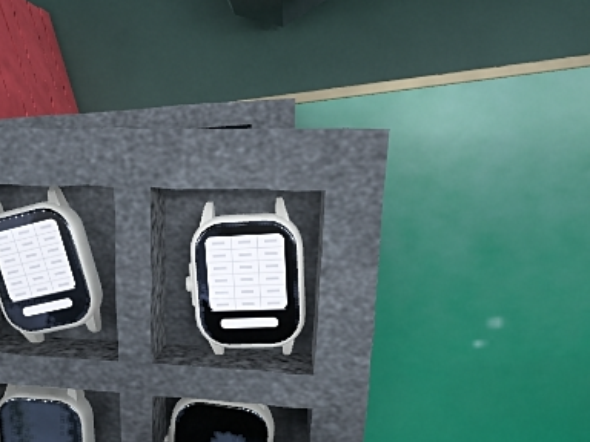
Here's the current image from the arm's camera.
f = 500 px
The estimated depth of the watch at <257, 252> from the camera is 16.9 cm.
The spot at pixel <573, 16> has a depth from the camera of 96.2 cm.
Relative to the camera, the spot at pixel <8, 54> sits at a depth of 74.3 cm.
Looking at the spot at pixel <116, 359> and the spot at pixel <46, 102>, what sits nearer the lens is the spot at pixel <116, 359>.
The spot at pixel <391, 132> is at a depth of 23.2 cm.
